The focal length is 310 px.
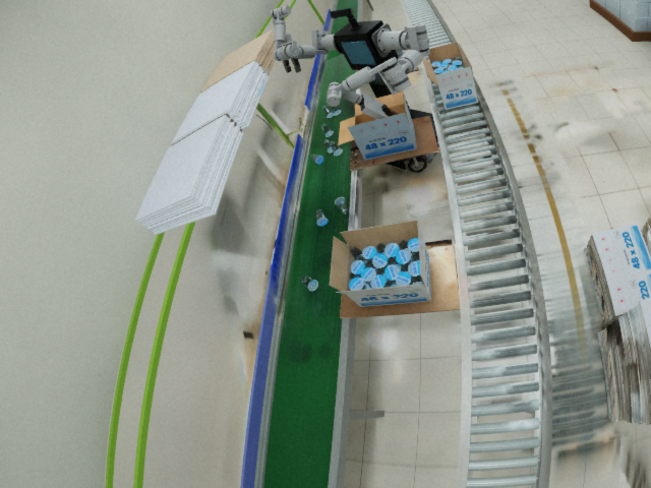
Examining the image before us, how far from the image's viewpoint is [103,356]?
1.163m

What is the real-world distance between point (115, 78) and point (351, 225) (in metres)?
1.635

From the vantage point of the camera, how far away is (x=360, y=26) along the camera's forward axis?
1525 millimetres

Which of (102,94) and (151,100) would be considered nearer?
(102,94)

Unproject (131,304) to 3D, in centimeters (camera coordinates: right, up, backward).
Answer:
(-99.4, -31.1, -137.2)

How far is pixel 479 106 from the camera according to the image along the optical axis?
5.218 feet

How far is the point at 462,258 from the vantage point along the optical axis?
123.8 centimetres

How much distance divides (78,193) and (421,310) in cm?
167.2

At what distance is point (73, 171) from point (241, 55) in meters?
1.469

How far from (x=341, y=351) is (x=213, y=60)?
2.361 m

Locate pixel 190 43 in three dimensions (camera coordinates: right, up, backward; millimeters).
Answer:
(-1046, 1559, -1921)

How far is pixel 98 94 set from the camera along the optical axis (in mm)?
1264

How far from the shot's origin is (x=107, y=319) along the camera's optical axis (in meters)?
1.229

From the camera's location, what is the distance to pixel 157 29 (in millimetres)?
1623

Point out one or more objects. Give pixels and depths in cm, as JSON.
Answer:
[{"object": "steel belt rail", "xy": [337, 446], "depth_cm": 110.0}, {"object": "container", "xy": [394, 249], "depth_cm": 119.8}, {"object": "open cardboard box", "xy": [359, 126], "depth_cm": 153.7}, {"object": "blue guard rail", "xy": [250, 456], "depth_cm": 119.1}, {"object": "filled carton", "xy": [457, 74], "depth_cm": 146.1}, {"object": "grey roller conveyor", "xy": [520, 222], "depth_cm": 117.6}]

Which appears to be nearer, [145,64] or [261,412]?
[261,412]

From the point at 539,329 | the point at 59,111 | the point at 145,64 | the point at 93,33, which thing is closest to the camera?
the point at 539,329

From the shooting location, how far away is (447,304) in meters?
1.183
